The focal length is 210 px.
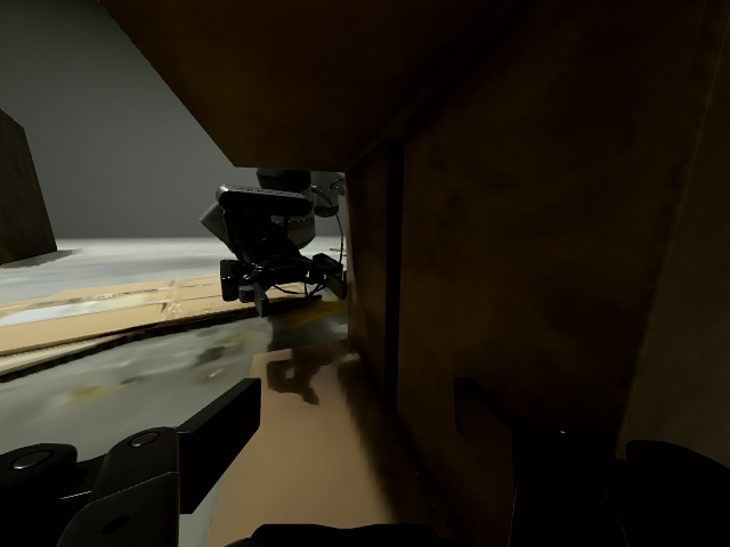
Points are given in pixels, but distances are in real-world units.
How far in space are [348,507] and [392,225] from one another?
309 mm

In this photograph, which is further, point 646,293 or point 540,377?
point 540,377

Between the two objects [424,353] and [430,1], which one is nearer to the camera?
[430,1]

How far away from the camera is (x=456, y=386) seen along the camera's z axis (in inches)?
3.60

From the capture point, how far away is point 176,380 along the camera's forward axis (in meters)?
0.256

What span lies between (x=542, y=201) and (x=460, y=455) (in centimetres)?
13.7

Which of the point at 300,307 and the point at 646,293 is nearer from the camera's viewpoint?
the point at 646,293

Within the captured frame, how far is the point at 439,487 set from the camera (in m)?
0.143

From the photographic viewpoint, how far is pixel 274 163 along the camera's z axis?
25.0 centimetres

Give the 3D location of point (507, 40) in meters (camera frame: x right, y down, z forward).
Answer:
(0.055, -0.090, 0.083)

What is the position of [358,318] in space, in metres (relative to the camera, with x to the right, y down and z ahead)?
(-0.009, 0.061, 0.292)

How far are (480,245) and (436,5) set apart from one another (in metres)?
0.090

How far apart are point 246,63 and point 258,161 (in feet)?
0.515

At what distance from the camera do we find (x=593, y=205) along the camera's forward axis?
62 mm

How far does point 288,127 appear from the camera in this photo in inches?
6.40

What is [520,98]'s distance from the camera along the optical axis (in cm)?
7.9

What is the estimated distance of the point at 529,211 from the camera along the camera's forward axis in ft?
0.257
